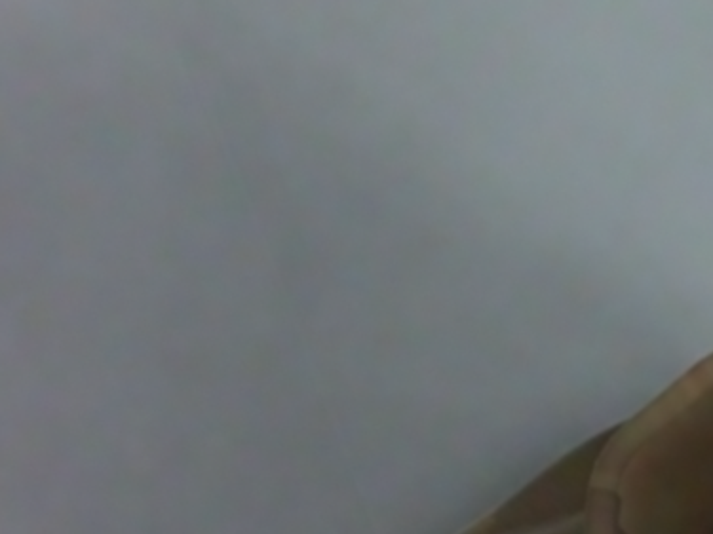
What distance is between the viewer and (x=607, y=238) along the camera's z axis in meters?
0.395

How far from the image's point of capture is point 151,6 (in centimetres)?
40.7

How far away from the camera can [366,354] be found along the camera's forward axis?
0.393m

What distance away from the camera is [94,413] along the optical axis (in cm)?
39.4

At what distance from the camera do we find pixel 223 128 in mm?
402

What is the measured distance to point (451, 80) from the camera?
40.1 cm

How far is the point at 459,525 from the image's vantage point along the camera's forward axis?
1.270ft

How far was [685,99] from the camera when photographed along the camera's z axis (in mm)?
398
